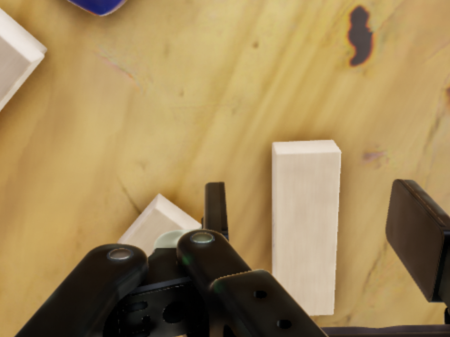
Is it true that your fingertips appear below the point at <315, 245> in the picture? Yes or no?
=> No.
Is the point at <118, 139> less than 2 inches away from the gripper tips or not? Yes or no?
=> No.
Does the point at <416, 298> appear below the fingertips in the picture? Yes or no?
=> Yes.
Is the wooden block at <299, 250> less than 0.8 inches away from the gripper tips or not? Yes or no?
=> No.
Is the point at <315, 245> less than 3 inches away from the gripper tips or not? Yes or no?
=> Yes.
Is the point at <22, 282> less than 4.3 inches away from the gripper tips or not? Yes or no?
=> No.
